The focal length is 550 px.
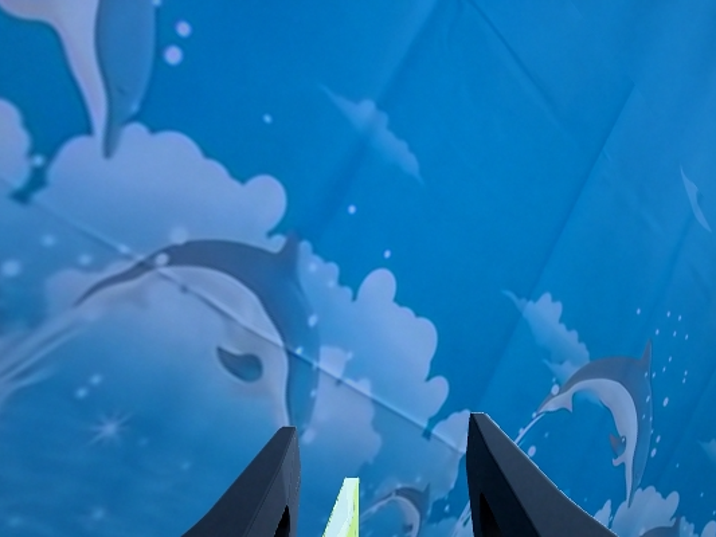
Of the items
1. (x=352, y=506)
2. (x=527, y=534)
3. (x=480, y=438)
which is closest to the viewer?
(x=527, y=534)

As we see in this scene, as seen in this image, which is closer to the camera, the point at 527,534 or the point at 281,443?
the point at 527,534

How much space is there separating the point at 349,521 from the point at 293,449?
0.099 meters

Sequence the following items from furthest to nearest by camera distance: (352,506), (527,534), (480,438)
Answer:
1. (352,506)
2. (480,438)
3. (527,534)

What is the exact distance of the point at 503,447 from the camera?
0.091 metres

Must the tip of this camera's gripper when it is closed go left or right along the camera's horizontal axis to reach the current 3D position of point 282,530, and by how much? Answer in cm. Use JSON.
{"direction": "left", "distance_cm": 1.9}

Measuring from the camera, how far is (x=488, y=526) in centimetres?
9.7

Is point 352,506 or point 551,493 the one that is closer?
point 551,493

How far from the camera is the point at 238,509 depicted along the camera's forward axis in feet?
0.260

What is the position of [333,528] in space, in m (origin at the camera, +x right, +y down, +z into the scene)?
(-0.008, 0.086, 0.181)

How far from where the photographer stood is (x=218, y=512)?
0.079m

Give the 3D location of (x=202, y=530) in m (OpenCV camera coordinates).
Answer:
(-0.021, 0.035, 0.074)

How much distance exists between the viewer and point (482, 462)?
0.309 feet

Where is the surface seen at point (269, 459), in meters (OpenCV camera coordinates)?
(-0.015, 0.033, 0.095)

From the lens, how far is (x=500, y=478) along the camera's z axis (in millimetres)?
83

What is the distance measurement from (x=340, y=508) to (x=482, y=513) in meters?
0.125

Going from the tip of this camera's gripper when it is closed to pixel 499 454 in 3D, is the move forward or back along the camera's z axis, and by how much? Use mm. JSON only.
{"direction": "back", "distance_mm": 24}

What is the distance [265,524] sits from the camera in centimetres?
8.3

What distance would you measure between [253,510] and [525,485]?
0.128 ft

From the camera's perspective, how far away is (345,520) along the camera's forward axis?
0.629ft

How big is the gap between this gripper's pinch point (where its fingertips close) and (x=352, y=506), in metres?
0.115

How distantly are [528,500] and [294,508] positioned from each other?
5.0 cm

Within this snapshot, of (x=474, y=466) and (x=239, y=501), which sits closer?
(x=239, y=501)

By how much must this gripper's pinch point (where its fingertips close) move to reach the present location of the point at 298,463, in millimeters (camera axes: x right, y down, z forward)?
(-17, 4, 0)

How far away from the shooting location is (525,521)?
71mm
